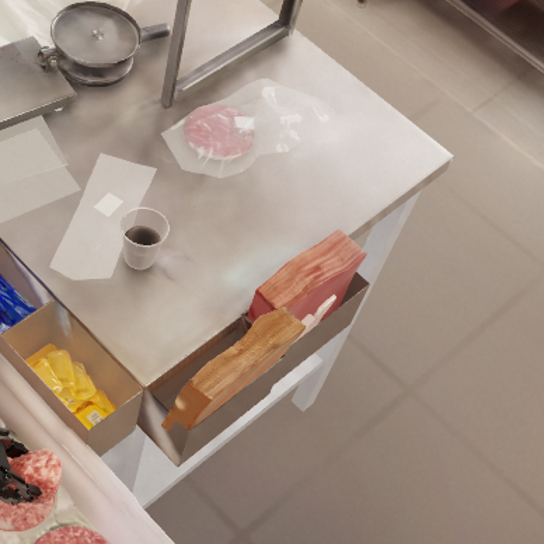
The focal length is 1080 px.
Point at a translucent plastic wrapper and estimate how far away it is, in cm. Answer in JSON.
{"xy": [98, 209], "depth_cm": 174.1}
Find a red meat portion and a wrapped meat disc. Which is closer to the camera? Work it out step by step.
Red meat portion: at (41, 474), depth ≈ 147.1 cm
Wrapped meat disc: at (216, 146), depth ≈ 181.4 cm
Compare the depths: 147.1 < 181.4
Closer to the camera: red meat portion
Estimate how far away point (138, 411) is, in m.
1.628
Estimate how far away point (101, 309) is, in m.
1.640
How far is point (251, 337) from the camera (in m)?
1.508
